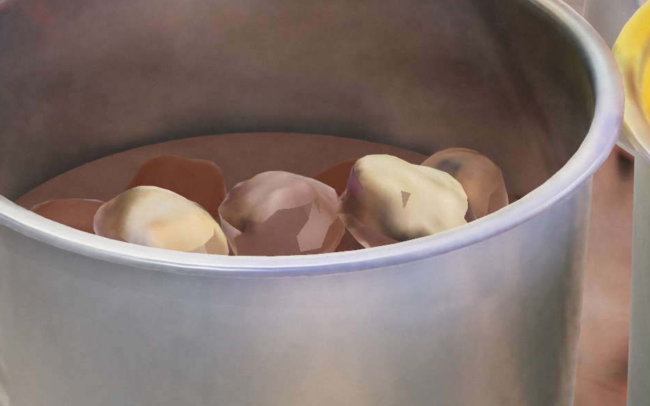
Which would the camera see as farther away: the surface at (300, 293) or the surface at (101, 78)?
The surface at (101, 78) lies farther out.
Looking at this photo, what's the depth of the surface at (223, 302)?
The surface at (223, 302) sits about 25.3 inches away.
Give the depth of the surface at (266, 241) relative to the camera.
Roughly 28.3 inches.
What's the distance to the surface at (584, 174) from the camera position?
I'd estimate 26.3 inches.
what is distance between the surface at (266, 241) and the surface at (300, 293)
Roughly 3.1 inches in a straight line.
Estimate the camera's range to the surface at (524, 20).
29.5 inches or so.
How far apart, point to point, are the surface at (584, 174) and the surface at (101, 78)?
I'd say 6.5 inches.
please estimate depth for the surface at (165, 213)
It's 27.8 inches away.
